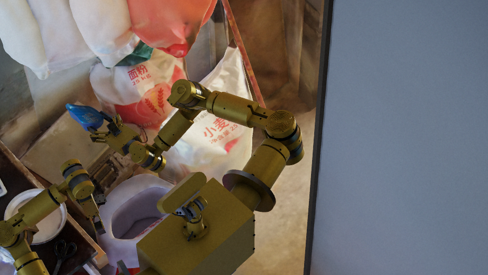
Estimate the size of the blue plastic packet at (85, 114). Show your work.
Physical size ~ 12.3 cm
Edges: (73, 104), (99, 127)
Apparent size = sqrt((99 - 73)**2 + (127 - 104)**2) = 35 px
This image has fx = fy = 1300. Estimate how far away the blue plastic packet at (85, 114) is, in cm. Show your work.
Depth = focal length * physical size / apparent size = 1300 * 12.3 / 35 = 456.9 cm
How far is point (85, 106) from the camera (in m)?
4.514
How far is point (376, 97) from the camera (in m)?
3.096
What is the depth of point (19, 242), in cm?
376.3
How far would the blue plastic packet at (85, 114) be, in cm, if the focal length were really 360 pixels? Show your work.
Depth = focal length * physical size / apparent size = 360 * 12.3 / 35 = 126.5 cm
